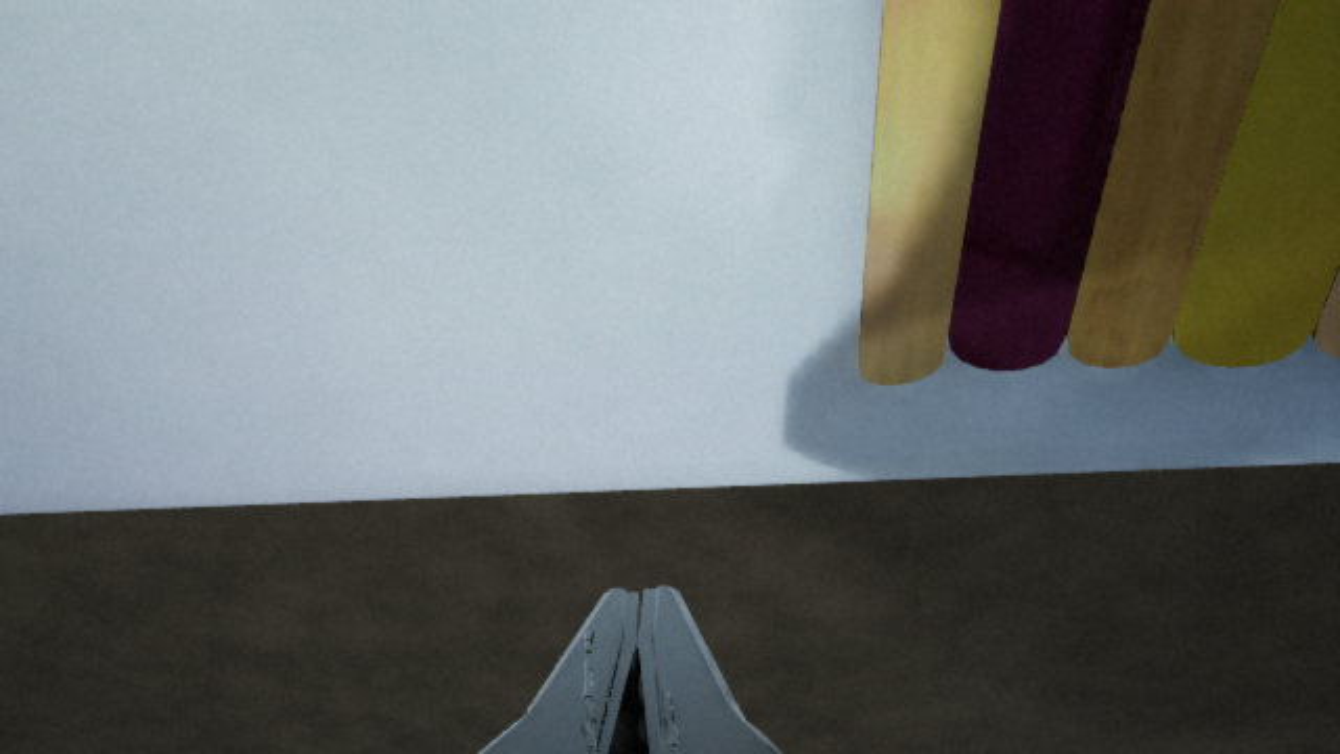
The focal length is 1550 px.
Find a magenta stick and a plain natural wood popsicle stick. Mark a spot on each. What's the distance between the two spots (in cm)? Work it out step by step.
Magenta stick: pixel (1039, 147), depth ≈ 14.6 cm
Plain natural wood popsicle stick: pixel (1160, 220), depth ≈ 15.2 cm
Difference in the image plane ≈ 1.5 cm
Depth difference = 15.2 - 14.6 = 0.6 cm
Total distance = sqrt(difference in the image plane^2 + depth difference^2) = sqrt(1.5^2 + 0.6^2) = 1.6 cm
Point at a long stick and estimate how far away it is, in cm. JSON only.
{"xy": [930, 95], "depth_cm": 14.1}
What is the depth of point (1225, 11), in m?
0.134
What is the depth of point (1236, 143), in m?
0.145
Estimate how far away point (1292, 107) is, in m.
0.141
